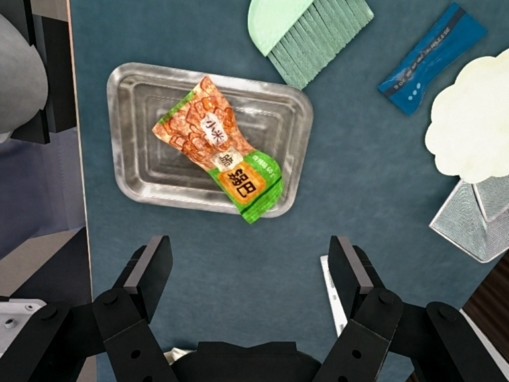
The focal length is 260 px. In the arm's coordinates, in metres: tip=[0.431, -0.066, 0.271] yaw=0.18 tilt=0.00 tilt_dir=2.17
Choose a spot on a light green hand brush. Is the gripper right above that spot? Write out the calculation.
Light green hand brush: at (262, 20)
Where the gripper would land: (253, 136)
Gap right in the picture ≈ 0.011 m
Gap up in the picture ≈ 0.134 m
Picture right, in the arm's axes = (cos(yaw), sin(yaw)) = (cos(0.18), sin(0.18)) = (0.984, 0.179)
Picture up, in the arm's axes = (-sin(yaw), cos(yaw)) = (-0.179, 0.984)
Move = gap right × picture right + gap up × picture up = 0.011 × (0.984, 0.179) + 0.134 × (-0.179, 0.984) = (-0.013, 0.134) m
Goal = tip + move = (0.431, -0.066) + (-0.013, 0.134) = (0.418, 0.068) m
Distance to move = √((-0.013)² + 0.134²) = 0.135 m
Lined up (within 0.02 m)? 0.135 ≥ 0.02, so no
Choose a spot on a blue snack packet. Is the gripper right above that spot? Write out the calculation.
Blue snack packet: at (454, 40)
Where the gripper would land: (253, 136)
Gap right in the picture ≈ 0.233 m
Gap up in the picture ≈ 0.115 m
Picture right, in the arm's axes = (cos(yaw), sin(yaw)) = (cos(0.18), sin(0.18)) = (0.984, 0.179)
Picture up, in the arm's axes = (-sin(yaw), cos(yaw)) = (-0.179, 0.984)
Move = gap right × picture right + gap up × picture up = 0.233 × (0.984, 0.179) + 0.115 × (-0.179, 0.984) = (0.209, 0.155) m
Goal = tip + move = (0.431, -0.066) + (0.209, 0.155) = (0.640, 0.089) m
Distance to move = √(0.209² + 0.155²) = 0.260 m
Lined up (within 0.02 m)? 0.260 ≥ 0.02, so no
